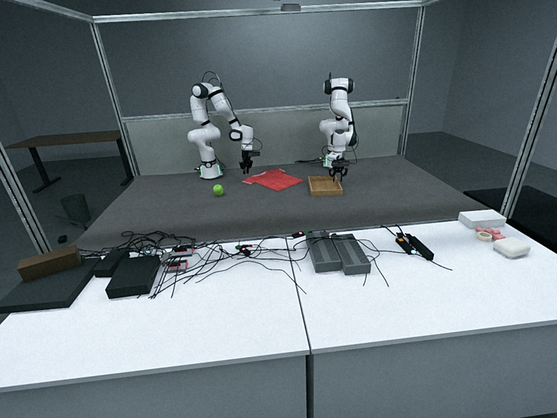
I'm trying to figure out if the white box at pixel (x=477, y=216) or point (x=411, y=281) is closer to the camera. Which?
Point (x=411, y=281).
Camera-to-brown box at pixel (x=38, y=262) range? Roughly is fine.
1.3 m.
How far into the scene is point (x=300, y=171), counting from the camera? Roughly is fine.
2.5 m.
